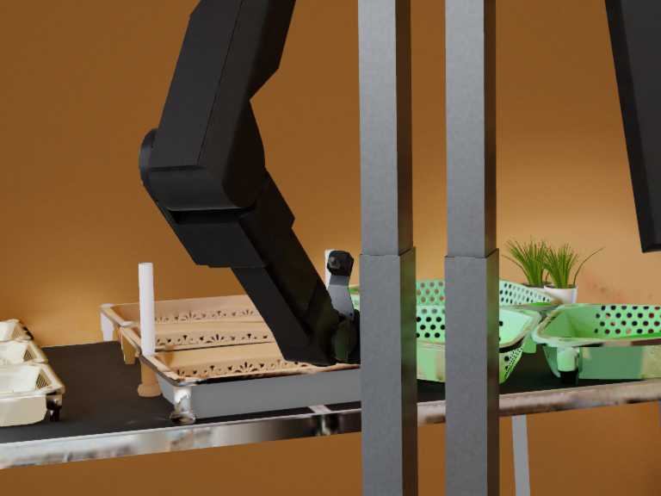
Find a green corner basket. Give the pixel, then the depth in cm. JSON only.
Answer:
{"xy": [594, 352], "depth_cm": 214.2}

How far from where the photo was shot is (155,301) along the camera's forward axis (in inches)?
99.20

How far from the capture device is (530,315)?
231.1 cm

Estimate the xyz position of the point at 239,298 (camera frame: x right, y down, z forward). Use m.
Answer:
(-0.150, 0.083, 2.557)

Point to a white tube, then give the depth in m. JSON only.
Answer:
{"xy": [149, 312], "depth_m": 2.089}

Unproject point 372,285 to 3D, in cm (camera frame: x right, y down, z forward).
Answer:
(4.5, 4.0, 166.7)

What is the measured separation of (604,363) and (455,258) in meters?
0.585

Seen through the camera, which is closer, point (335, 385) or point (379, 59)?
point (379, 59)

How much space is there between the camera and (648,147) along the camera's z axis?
1.692m

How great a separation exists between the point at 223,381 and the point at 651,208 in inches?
23.19

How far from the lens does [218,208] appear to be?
162.2cm

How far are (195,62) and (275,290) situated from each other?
0.884 ft

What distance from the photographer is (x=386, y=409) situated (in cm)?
168.2

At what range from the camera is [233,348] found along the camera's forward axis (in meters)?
2.149

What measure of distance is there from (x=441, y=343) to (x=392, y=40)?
0.611 meters

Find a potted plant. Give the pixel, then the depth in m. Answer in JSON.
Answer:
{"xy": [567, 294], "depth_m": 2.534}

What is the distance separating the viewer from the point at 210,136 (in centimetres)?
158.8

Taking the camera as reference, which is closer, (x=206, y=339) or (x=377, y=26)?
(x=377, y=26)

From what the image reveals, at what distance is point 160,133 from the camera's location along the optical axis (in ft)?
5.295

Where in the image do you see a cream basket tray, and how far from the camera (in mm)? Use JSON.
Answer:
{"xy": [33, 356], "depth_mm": 2183}

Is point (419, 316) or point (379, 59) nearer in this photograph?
point (379, 59)
